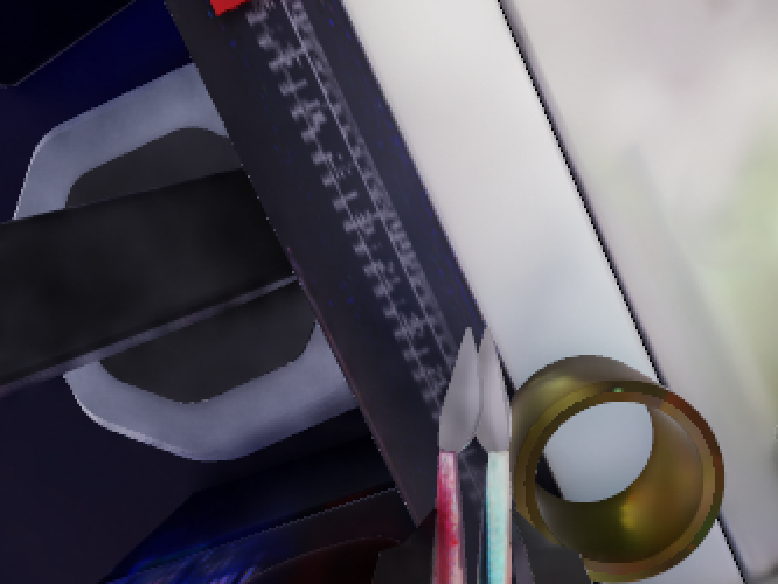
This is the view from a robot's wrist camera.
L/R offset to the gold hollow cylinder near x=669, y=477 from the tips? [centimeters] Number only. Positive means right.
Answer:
+8.4
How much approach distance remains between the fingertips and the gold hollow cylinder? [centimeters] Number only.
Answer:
5.6
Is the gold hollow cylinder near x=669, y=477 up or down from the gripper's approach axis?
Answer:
down
